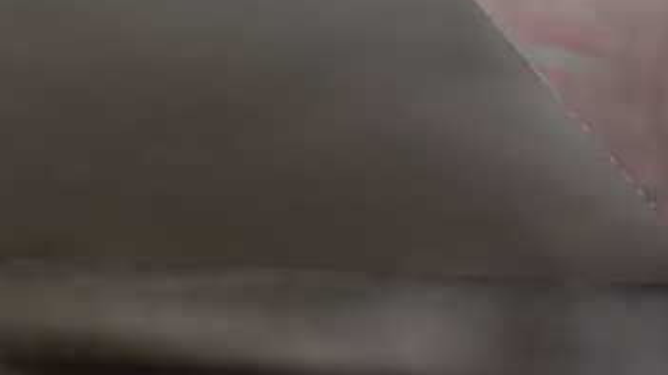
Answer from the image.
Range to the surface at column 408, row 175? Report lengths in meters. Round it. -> 0.08 m
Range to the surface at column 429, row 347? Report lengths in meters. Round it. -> 0.07 m
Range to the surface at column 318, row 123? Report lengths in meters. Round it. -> 0.09 m
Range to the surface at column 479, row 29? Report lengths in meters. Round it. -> 0.12 m
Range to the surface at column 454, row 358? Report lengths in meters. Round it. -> 0.07 m
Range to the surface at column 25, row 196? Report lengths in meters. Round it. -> 0.07 m
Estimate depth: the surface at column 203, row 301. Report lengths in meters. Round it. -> 0.06 m
